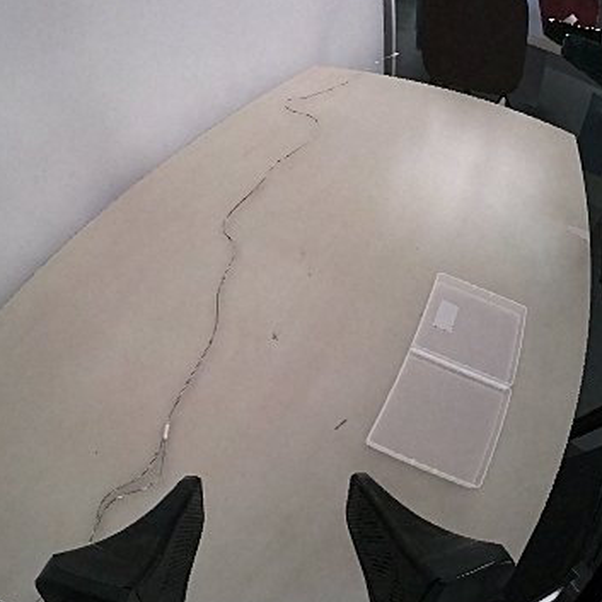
distance from camera to the translucent case at pixel (444, 437), in inches? Reply in plain English.
=> 9.9 inches, roughly.
Say how far the translucent case at pixel (444, 437) is from the spot at pixel (553, 367). Give it in inches. Reply in plain English.
=> About 5.7 inches.
What is the Euclidean distance between the spot at pixel (24, 425) and the spot at pixel (254, 275), in inches? Reply in plain English.
=> Roughly 13.1 inches in a straight line.
Please report the distance between the lens and the spot at pixel (553, 367). Give it in inches. Reply in plain English.
=> About 10.6 inches from the camera.
Please estimate how far the spot at pixel (111, 442) lies from the spot at pixel (393, 208). Give it in inches. Reply in plain English.
=> roughly 16.5 inches
Can you tell if the spot at pixel (111, 442) is closer to the camera than the spot at pixel (254, 275)? Return a boolean.
=> True
how far is it the spot at pixel (251, 418) to the spot at pixel (413, 312)
Give it in inches. Reply in plain English.
=> That's roughly 7.3 inches.
Guess how far the spot at pixel (393, 208) is from the lens. Give it in inches. Reply in plain English.
=> Maybe 15.9 inches.
